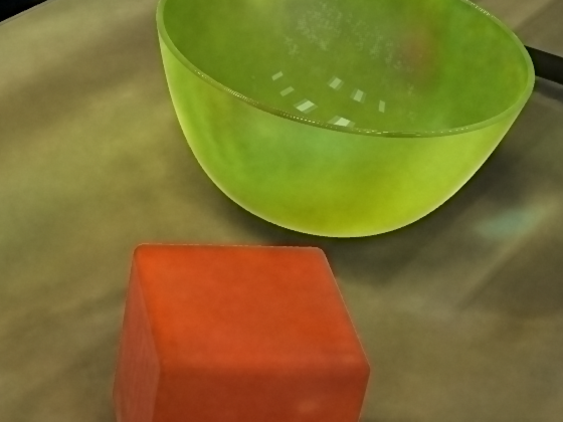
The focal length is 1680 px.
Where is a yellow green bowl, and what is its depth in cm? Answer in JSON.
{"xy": [335, 140], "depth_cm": 48.6}
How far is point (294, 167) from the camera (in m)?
0.498
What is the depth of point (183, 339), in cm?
39.6
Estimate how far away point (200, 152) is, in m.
0.526
